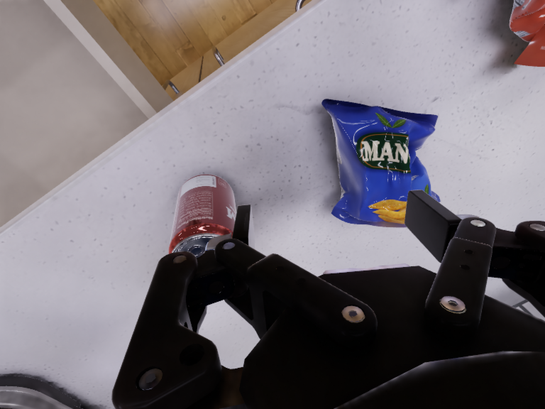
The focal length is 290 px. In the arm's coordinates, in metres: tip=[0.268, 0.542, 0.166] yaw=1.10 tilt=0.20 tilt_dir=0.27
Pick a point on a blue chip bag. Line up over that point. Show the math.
Blue chip bag: at (365, 144)
Going straight down, the gripper lands at: (277, 128)
Error right in the picture ~ 0.071 m
Error up in the picture ~ -0.009 m
Picture right, in the arm's axes = (cos(yaw), sin(yaw)) = (cos(1.10), sin(1.10)) = (0.454, 0.891)
Picture up, in the arm's axes = (-sin(yaw), cos(yaw)) = (-0.891, 0.454)
Move = error right * picture right + error up * picture up = 0.071 * (0.454, 0.891) + (-0.009) * (-0.891, 0.454) = (0.040, 0.059) m
New position = tip + move = (0.268, 0.542) + (0.040, 0.059) = (0.308, 0.601) m
Length of the move = sqrt(0.040**2 + 0.059**2) = 0.071 m
Already lined up (within 0.02 m)? 0.071 >= 0.02, so no
